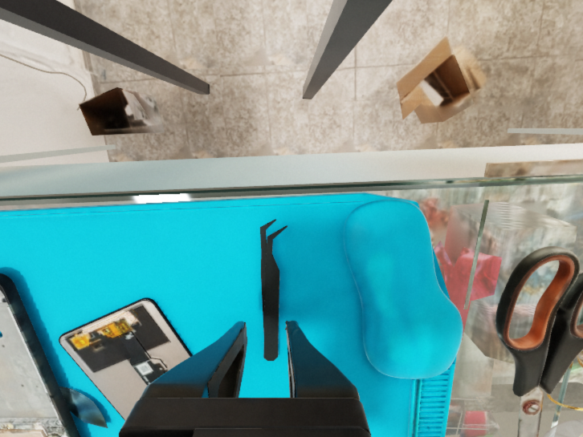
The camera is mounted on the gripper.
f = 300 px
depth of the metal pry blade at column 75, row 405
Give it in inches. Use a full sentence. The metal pry blade at column 75, row 405 sits 8.1 in from the camera.
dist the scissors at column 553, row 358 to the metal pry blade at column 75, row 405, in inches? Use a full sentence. The distance separating the scissors at column 553, row 358 and the metal pry blade at column 75, row 405 is roughly 12.9 in.
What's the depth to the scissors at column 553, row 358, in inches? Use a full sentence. The camera depth at the scissors at column 553, row 358 is 7.7 in.
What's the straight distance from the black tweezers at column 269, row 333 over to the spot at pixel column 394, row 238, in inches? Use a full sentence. The distance from the black tweezers at column 269, row 333 to the spot at pixel column 394, row 238 is 3.9 in.
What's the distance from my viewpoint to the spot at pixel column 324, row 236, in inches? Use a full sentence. The spot at pixel column 324, row 236 lies at roughly 6.8 in from the camera.
